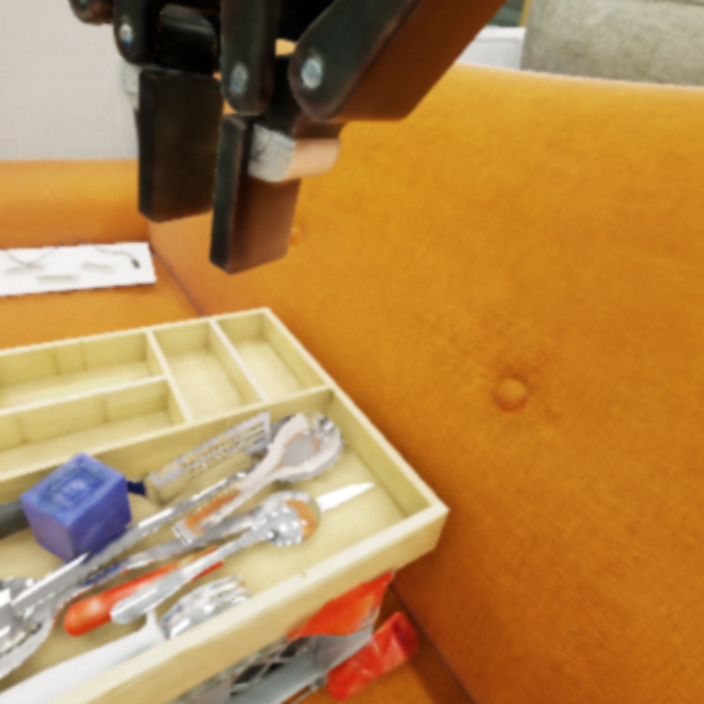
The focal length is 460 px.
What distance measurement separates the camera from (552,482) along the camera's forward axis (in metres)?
0.310

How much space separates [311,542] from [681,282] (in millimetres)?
292

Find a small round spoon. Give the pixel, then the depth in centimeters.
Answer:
[274,511], 32.6 centimeters

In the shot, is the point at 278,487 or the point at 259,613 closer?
the point at 259,613

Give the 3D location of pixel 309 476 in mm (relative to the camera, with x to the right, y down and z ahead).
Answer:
(-32, 94, 363)

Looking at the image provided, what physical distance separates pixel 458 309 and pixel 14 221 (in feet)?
3.062

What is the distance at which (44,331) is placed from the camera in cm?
68.7

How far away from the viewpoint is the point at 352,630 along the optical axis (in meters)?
0.339

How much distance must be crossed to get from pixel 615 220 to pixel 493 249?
0.090 m

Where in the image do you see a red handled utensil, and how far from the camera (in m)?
[94,611], 0.263 m

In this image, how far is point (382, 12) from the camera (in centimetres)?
6.5

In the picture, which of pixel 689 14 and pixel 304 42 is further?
pixel 689 14

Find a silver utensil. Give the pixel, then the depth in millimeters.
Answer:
[24, 605], 258 millimeters

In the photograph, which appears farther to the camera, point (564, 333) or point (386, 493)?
point (386, 493)

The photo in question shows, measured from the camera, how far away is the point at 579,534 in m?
0.296

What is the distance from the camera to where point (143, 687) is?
0.231 metres

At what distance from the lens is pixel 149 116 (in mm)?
109

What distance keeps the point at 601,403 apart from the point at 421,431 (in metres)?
0.142

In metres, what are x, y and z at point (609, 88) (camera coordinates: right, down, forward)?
(0.214, -0.220, 0.371)

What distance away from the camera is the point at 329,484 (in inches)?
14.70
